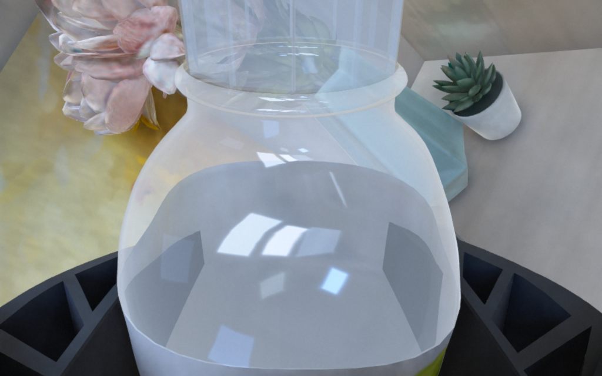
distance camera to the spot at (92, 358) ... 71 mm.
distant one of the small potted succulent near (478, 104), the spot at (524, 274) ... The small potted succulent near (478, 104).
sensor-to-spot at (464, 333) distance ... 80 mm.
